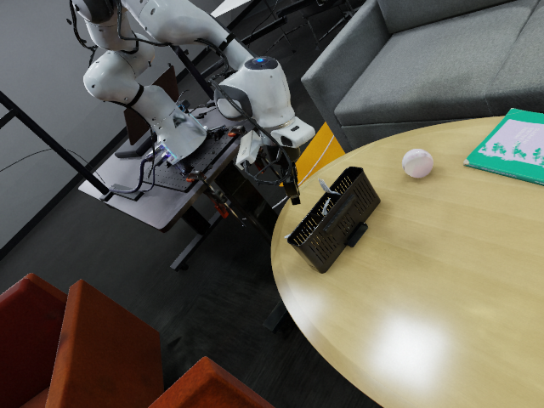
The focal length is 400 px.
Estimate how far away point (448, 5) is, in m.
1.73
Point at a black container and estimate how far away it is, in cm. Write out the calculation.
Pixel: (345, 206)
Opposite edges: (300, 256), (367, 176)
Apparent size = √((367 − 300)² + (256 − 176)²) = 104 px
Real size ≈ 25.9 cm
Distance = focal length × real size ÷ apparent size = 400 × 25.9 ÷ 104 = 99.6 cm
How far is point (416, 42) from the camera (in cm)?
180.0
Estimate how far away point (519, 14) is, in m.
1.49
